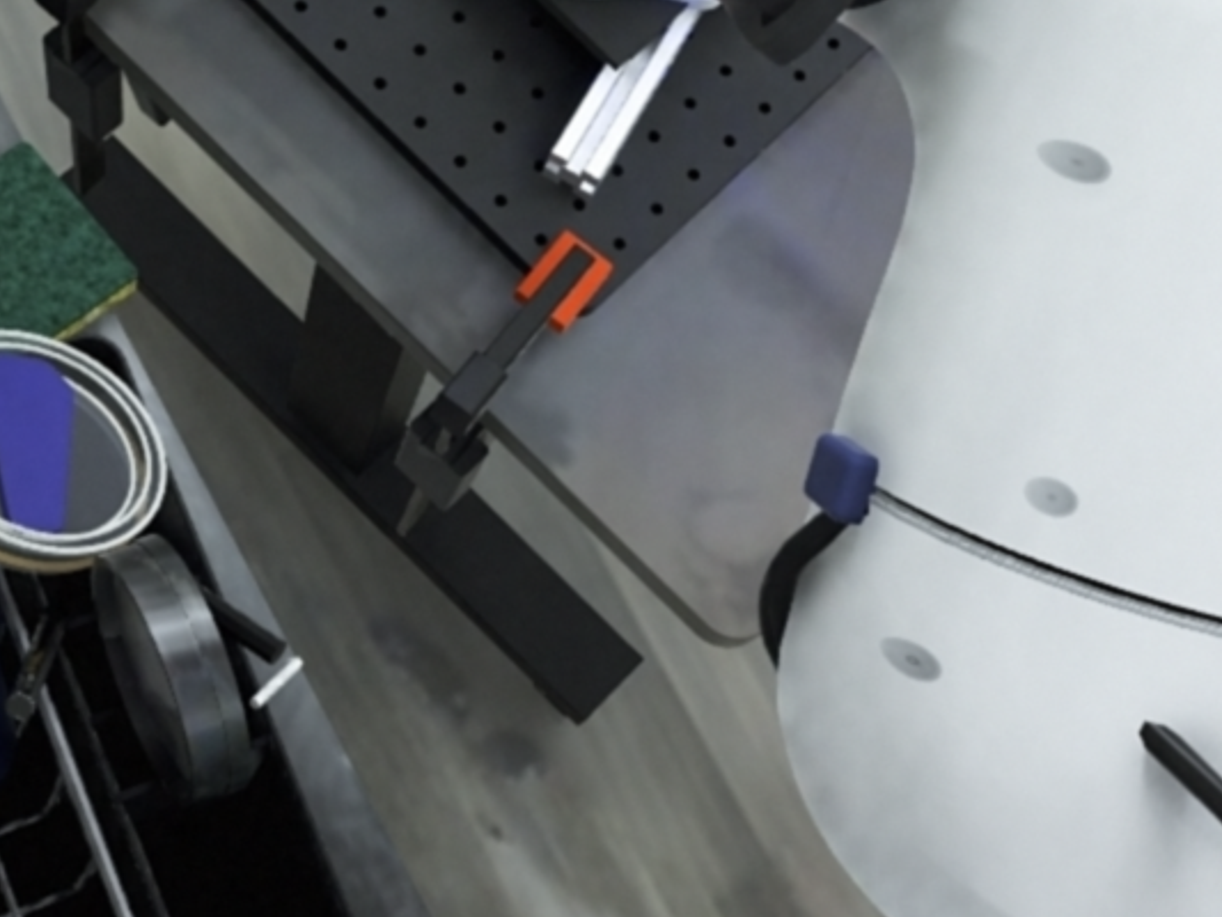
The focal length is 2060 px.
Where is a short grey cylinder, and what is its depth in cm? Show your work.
Position in the image: (152, 613)
Endpoints: (145, 536), (249, 780)
Size in pixels = √((249 − 145)² + (780 − 536)²) = 265 px
True size ≈ 8.5 cm
Distance = focal length × true size ÷ size in pixels = 2060 × 8.5 ÷ 265 = 66.1 cm
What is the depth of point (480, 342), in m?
0.912
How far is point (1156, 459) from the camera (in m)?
0.308
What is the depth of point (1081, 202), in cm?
31.4
